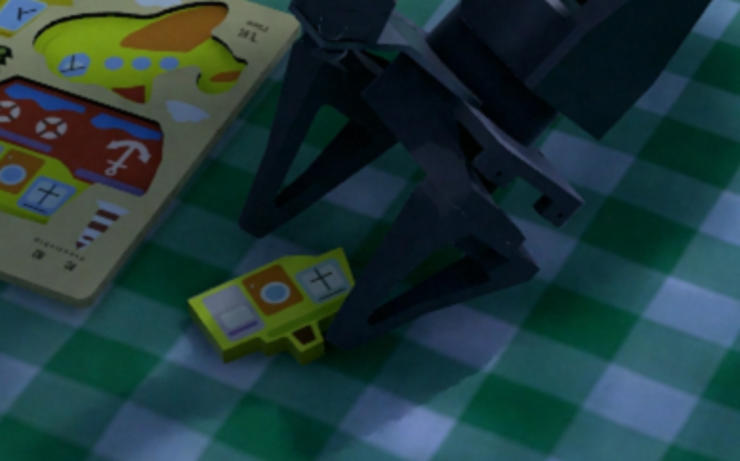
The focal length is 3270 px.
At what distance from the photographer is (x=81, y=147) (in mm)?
1319

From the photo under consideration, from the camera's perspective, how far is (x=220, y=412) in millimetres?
1220

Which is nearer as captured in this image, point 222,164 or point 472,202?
point 472,202

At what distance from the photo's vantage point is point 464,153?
124.0 cm

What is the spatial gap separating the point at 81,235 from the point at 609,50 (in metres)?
0.229

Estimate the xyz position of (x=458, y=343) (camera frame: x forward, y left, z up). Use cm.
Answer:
(124.1, -3.4, -4.3)

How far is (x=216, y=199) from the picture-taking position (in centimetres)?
129.9

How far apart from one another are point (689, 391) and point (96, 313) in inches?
9.05

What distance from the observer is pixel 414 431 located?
3.981ft

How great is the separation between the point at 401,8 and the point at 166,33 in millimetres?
99

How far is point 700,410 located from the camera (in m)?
1.215

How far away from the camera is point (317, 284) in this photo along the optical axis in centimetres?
125.4

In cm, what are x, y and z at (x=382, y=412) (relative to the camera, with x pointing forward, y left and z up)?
(122.0, -0.5, -6.8)

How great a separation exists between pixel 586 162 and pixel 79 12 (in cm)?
22.8

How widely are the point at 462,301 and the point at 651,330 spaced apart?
7.4 cm

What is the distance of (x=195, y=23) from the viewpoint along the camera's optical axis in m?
1.367

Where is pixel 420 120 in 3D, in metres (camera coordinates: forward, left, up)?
(1.198, -0.018, 0.040)

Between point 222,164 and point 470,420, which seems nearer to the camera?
point 470,420

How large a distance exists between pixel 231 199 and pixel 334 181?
0.161ft

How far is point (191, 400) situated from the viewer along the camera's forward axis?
1.223 m
